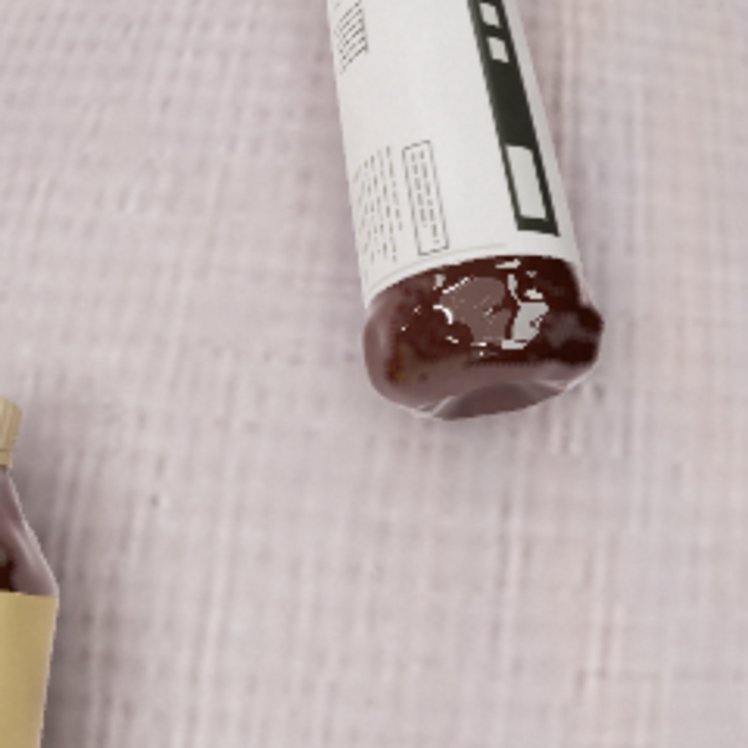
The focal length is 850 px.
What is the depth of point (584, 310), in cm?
19.8
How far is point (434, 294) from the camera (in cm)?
18.9
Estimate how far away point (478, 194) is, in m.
0.196
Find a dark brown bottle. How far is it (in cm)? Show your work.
Position in the image: (441, 113)
Edges: (342, 145), (548, 123)
Apparent span = √((548 − 342)² + (145 − 123)²) = 207 px
Real span ≈ 5.4 cm
Depth = focal length × real span / apparent span = 850 × 5.4 / 207 = 22.2 cm
